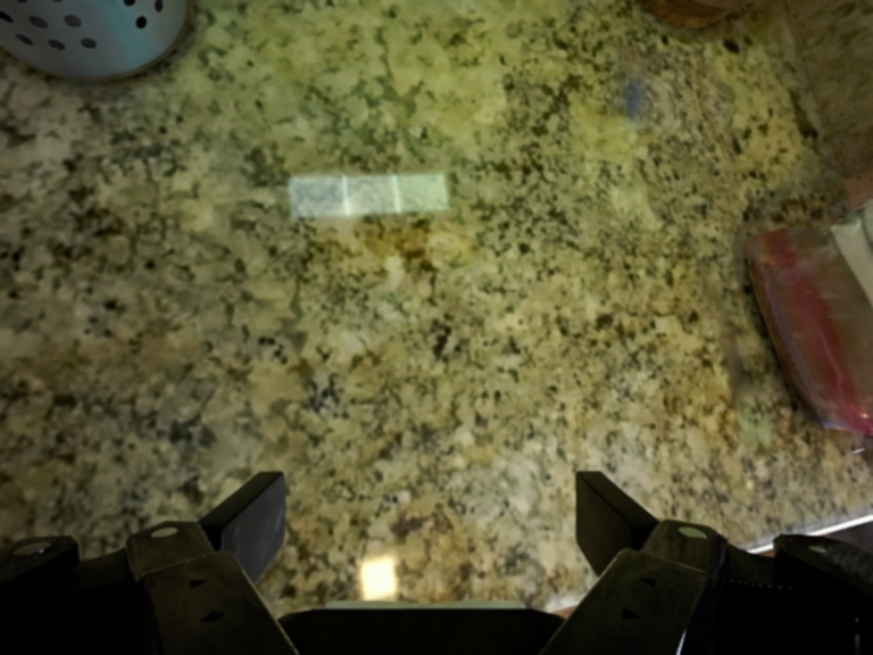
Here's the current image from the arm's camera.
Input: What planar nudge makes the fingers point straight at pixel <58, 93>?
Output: Left by 23.4 cm / up by 20.0 cm.
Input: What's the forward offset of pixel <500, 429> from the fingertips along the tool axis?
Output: 14.8 cm.
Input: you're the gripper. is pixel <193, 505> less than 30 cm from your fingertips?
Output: Yes.
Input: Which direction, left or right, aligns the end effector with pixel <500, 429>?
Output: Right.
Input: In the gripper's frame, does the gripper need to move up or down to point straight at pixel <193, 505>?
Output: Down.
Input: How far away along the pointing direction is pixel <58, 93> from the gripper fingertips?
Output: 12.6 cm.
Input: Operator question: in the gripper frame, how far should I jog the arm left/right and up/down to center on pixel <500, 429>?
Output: Right by 4.6 cm / down by 1.4 cm.
